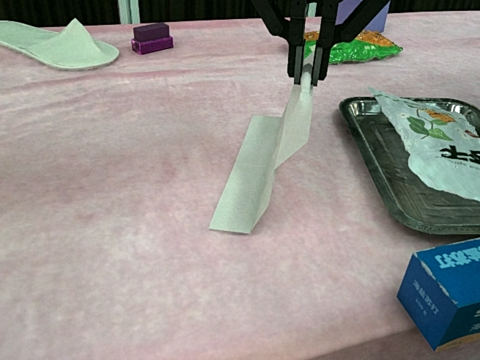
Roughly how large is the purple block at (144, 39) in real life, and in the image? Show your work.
True size ≈ 6.6 cm
Edges: (131, 42), (169, 34)
Apparent size = sqrt((169 - 131)^2 + (42 - 34)^2) = 39 px
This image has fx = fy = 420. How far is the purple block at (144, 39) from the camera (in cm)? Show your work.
Distance from the camera = focal length * true size / apparent size = 420 * 6.6 / 39 = 71.1 cm
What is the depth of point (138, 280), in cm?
32.6
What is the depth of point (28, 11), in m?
1.066
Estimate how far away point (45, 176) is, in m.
0.428
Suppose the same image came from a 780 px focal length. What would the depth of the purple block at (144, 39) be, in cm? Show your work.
Distance from the camera = focal length * true size / apparent size = 780 * 6.6 / 39 = 132.0 cm
